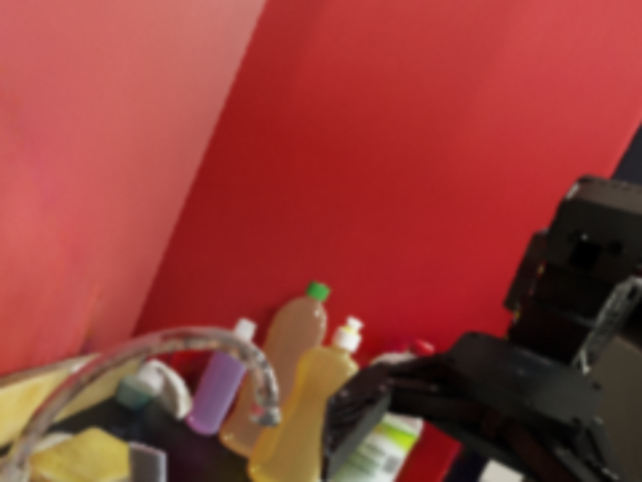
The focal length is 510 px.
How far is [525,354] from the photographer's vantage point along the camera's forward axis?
35.9cm

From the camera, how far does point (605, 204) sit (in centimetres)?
32.1

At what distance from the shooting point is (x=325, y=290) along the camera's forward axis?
29.89 inches

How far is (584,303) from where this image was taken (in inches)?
14.11

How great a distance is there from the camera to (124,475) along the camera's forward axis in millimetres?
494

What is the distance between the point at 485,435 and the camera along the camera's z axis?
1.142 feet

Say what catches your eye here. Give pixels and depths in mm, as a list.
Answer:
- chrome tap spout (255,360): 361 mm
- purple bottle (212,405): 735 mm

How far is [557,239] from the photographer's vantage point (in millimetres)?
340

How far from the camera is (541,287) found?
36.7 cm
